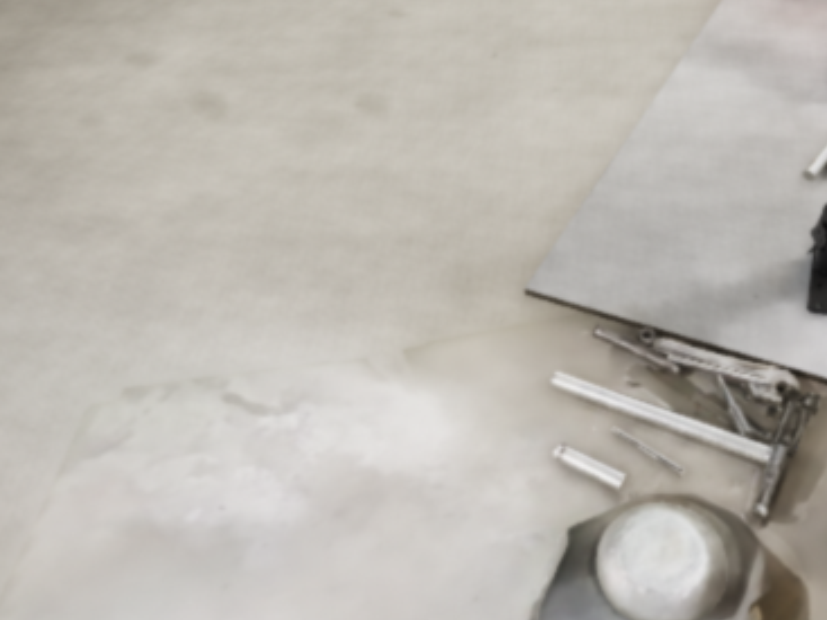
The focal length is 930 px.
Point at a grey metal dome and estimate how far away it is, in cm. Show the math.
Pixel: (661, 569)
Endpoints: (597, 565), (727, 565)
Size in pixels = 727 - 597 = 130 px
True size: about 16.5 cm
Depth = focal length * true size / size in pixels = 930 * 16.5 / 130 = 118.0 cm
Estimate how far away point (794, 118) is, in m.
1.763
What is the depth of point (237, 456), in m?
1.447
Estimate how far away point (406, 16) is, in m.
2.204
